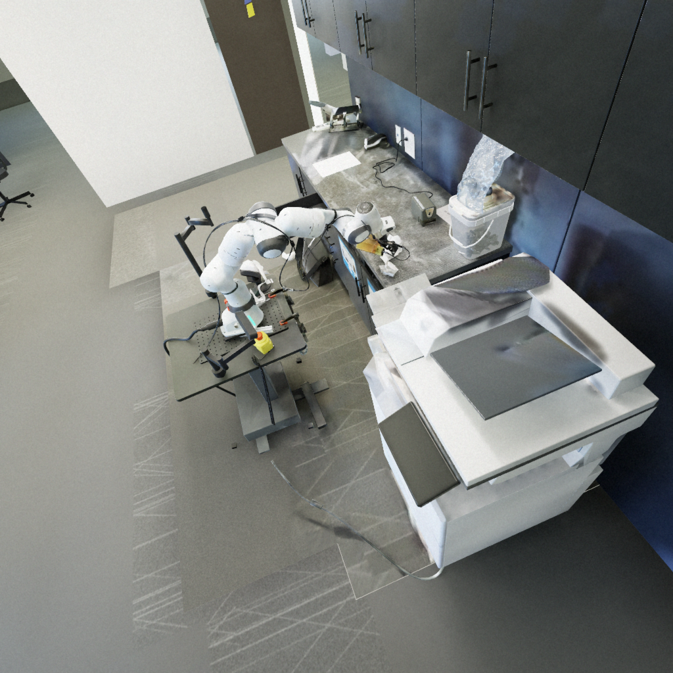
Input: What's the distance to the clear plastic bag near (x=482, y=158) from the camera position?
Output: 157 cm
Input: please estimate depth for the clear plastic bucket near (x=464, y=229)
Output: 170 cm
Input: How much farther into the scene does the spot at (x=417, y=245) lie than the spot at (x=440, y=58)?
Output: 68 cm
